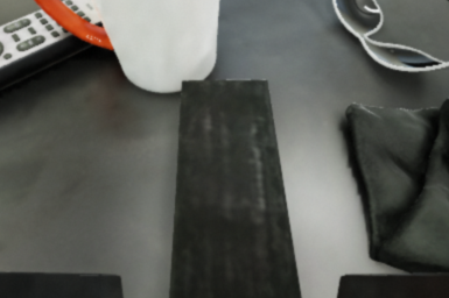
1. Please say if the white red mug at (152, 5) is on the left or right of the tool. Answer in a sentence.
For alignment with the white red mug at (152, 5), the direction of travel is left.
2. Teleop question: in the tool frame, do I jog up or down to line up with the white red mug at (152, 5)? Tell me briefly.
Move the gripper up.
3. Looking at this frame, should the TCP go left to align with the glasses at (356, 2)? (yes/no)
no
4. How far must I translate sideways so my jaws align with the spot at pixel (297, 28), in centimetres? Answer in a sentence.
Lining my fingers up with the spot at pixel (297, 28) takes a sideways move of 6.8 centimetres to the right.
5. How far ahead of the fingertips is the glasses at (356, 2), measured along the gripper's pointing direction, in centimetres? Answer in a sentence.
The axial distance from the jaws to the glasses at (356, 2) is 20.5 centimetres.
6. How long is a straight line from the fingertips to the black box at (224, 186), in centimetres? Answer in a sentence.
From the fingertips, the distance to the black box at (224, 186) comes to 5.1 centimetres.
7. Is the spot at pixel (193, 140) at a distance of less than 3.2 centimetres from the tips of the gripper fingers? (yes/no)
no
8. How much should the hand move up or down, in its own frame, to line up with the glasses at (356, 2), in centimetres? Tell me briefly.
You'd move 11.9 centimetres up.
